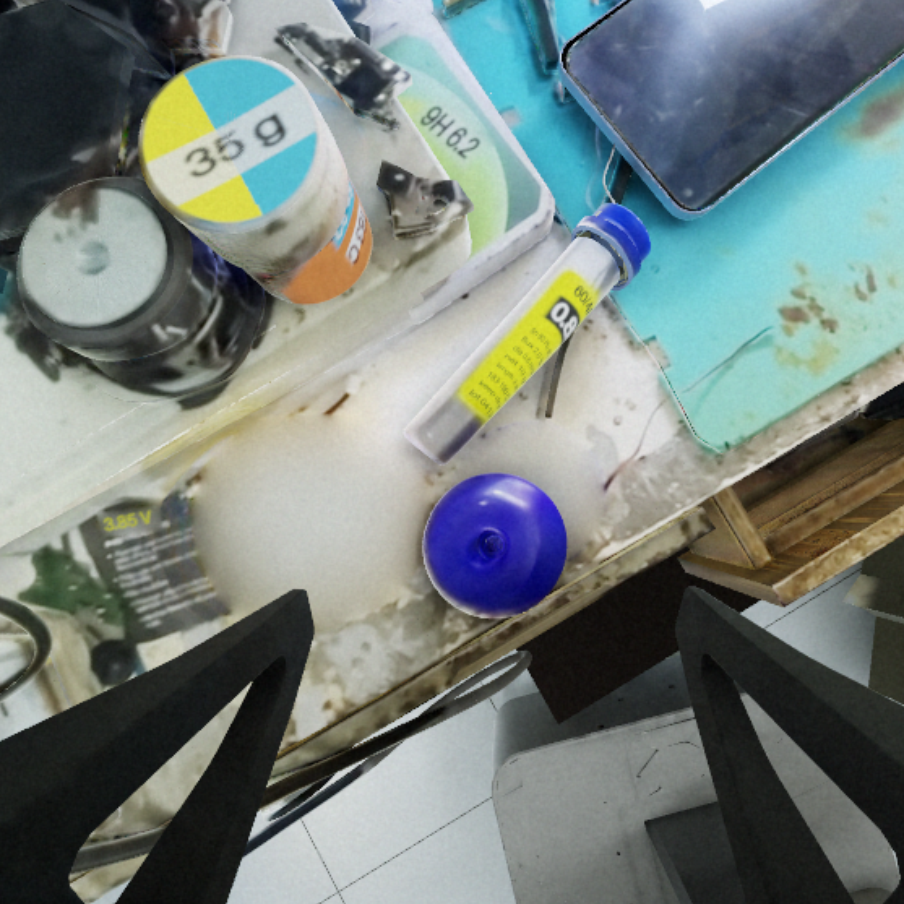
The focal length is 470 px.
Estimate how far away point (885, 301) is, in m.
0.17
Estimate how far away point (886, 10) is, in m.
0.17
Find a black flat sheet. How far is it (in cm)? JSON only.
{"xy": [49, 135], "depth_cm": 11.7}
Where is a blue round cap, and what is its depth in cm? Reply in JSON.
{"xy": [516, 526], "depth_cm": 15.3}
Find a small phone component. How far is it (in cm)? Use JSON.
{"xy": [367, 80], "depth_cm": 13.2}
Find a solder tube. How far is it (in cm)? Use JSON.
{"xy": [450, 408], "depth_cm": 15.1}
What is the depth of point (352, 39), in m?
0.13
